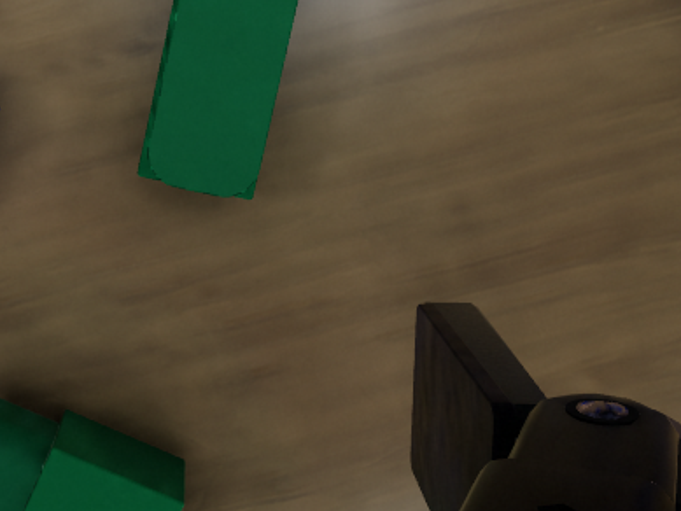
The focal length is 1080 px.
In the plane perpendicular to the gripper's axis, the tool must move to align with the green block seen at (84, 503) by 28 millimeters left and 77 millimeters down.
The small green block seen at (228, 123) appears at a camera distance of 261 millimeters.
The lateral correction needed for the point at (366, 212) is to the right.
